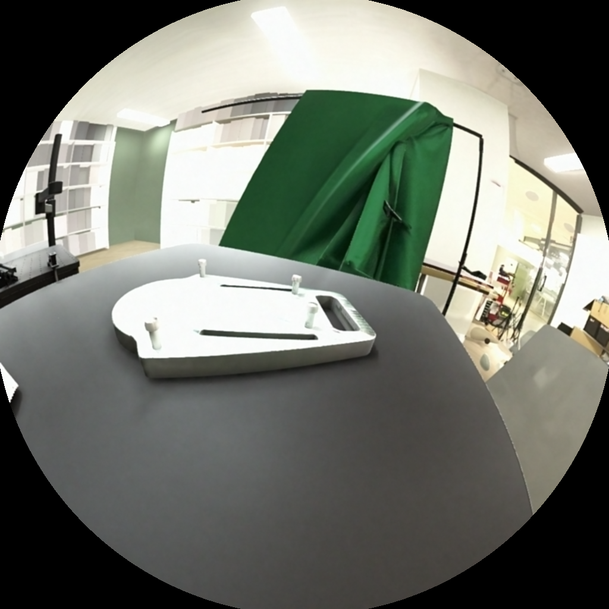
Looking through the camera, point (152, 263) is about 35.9 centimetres away.
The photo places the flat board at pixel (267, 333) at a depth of 18.0 centimetres.
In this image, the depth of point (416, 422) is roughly 13.1 centimetres.
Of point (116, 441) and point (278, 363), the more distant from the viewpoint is point (278, 363).
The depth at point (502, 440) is 10.1 centimetres.
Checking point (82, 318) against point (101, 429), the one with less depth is point (101, 429).
